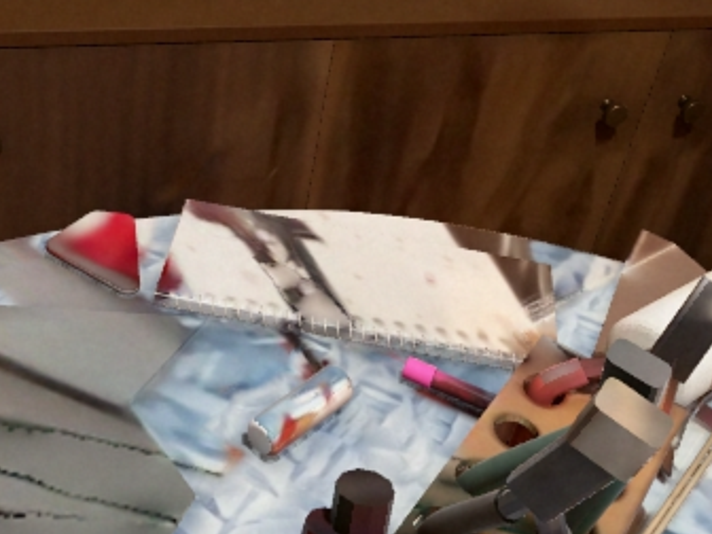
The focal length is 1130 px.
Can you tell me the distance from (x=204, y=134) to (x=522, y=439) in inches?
28.38

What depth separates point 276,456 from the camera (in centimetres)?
63.5

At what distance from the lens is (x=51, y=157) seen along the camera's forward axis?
120.2 centimetres

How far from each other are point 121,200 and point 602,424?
37.60 inches

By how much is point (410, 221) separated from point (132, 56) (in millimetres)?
464

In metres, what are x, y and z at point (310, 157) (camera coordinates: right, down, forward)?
(-0.054, -0.127, 1.313)

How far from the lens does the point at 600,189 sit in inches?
59.06

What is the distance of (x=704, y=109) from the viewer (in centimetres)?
142.0

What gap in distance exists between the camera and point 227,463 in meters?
0.626

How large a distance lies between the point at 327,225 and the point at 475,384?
0.512 ft

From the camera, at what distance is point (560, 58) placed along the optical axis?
4.359ft

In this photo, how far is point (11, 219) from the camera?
1.240 m

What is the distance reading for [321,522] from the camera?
423 millimetres

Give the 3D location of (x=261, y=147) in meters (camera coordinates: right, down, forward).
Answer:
(-0.108, -0.137, 1.281)
